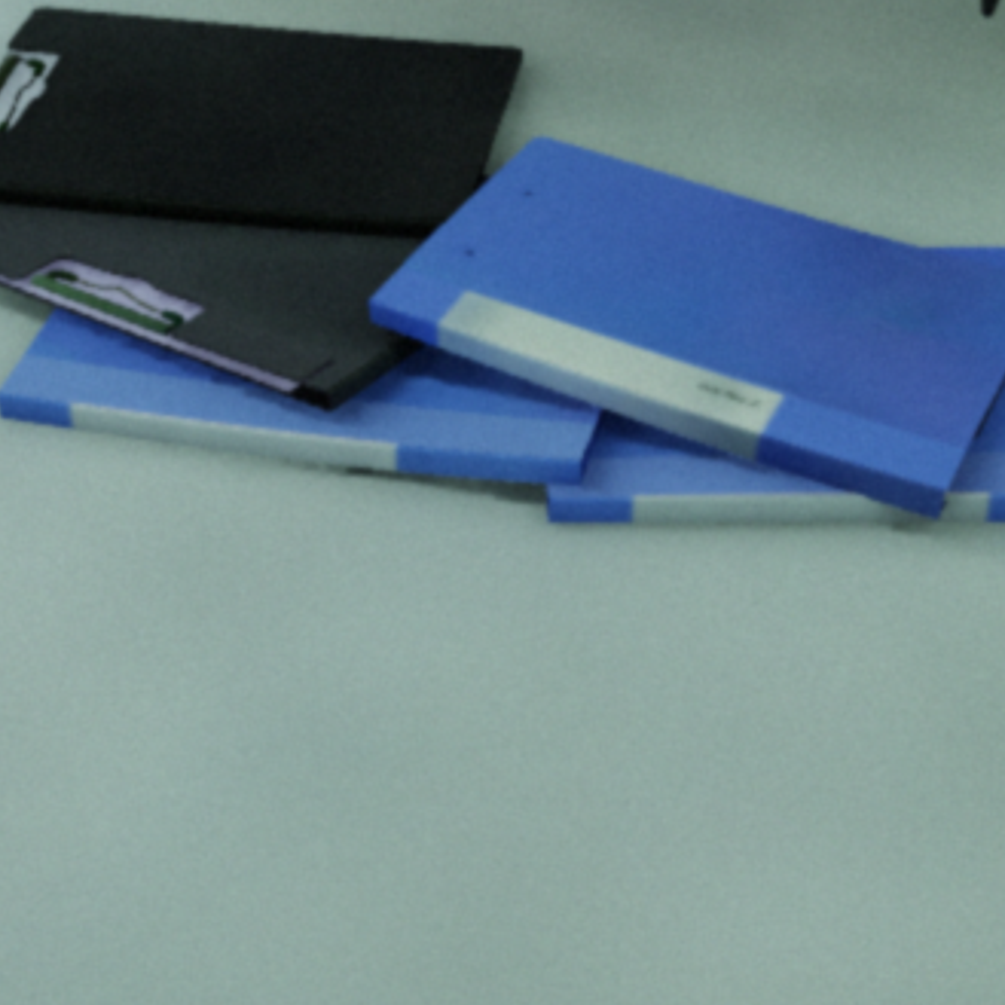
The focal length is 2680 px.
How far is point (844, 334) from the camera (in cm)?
140.5
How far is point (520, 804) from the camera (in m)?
1.183
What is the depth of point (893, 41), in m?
1.692
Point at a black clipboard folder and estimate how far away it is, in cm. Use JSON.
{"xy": [306, 288], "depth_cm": 145.2}
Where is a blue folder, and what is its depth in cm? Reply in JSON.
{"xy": [872, 371], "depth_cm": 137.7}
